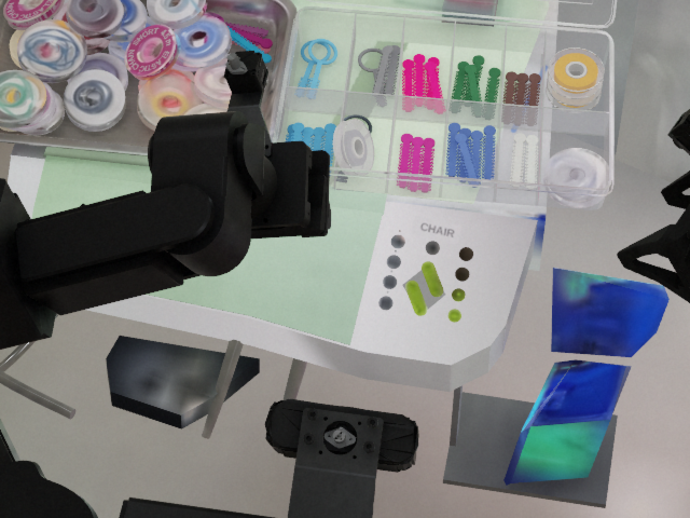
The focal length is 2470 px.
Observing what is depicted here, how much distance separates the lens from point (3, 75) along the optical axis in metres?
2.188

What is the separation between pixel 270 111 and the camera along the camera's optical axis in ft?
7.194

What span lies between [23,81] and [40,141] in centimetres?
6.0

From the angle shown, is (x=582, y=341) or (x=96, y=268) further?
(x=582, y=341)

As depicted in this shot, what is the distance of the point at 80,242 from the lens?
1763mm

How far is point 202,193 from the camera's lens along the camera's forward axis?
174.5cm

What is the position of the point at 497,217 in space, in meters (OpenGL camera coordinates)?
(0.133, 0.036, -2.151)

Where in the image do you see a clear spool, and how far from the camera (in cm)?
[346, 139], 213.9 cm

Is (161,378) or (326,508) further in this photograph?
(161,378)

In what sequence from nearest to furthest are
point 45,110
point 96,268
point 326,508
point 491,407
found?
point 326,508
point 96,268
point 45,110
point 491,407

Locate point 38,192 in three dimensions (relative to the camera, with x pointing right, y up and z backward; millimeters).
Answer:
(-269, 58, -2172)

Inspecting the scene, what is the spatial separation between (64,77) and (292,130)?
0.209 m

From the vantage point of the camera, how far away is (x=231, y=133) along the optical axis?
177.2 centimetres

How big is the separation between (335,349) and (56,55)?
36.4cm

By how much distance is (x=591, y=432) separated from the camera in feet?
7.218

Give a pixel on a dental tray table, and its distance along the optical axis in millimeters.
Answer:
(452, 295), 2132 millimeters

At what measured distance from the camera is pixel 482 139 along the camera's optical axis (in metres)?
2.193

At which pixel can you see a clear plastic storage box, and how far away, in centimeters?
(334, 103), 219.5 centimeters

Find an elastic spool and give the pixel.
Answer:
[64,57]

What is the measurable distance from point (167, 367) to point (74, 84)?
0.264m

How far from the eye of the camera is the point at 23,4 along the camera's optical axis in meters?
2.243
